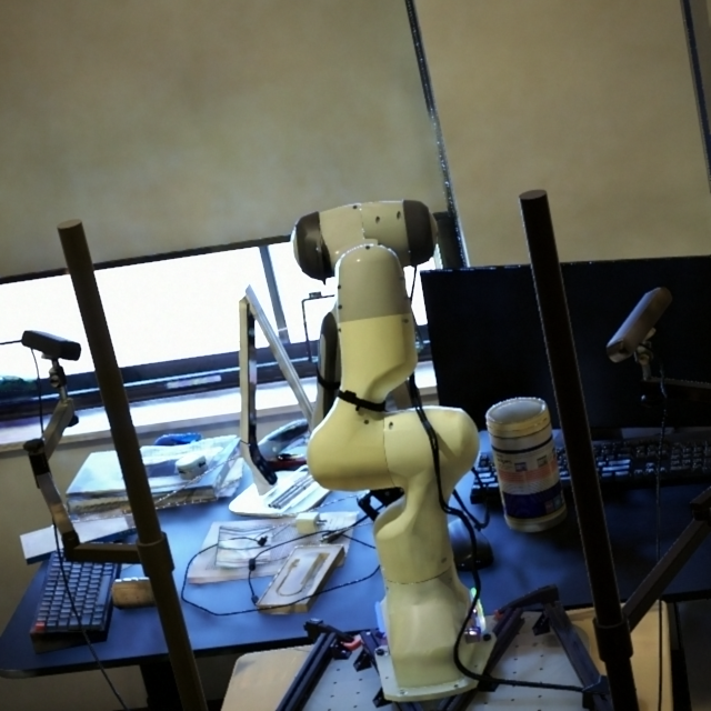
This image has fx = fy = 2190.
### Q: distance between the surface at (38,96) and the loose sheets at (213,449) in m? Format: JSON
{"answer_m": 0.79}

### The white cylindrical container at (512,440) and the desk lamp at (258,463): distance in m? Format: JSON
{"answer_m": 0.61}

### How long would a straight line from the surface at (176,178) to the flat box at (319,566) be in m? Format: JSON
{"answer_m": 0.96}

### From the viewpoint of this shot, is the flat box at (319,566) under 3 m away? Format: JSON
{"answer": false}

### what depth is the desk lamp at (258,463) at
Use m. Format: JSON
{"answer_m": 4.11}

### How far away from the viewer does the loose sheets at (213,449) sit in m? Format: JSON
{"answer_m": 4.26}

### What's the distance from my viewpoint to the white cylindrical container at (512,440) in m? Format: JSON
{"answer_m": 3.70}

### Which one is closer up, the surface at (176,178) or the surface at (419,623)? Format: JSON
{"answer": "surface at (419,623)"}

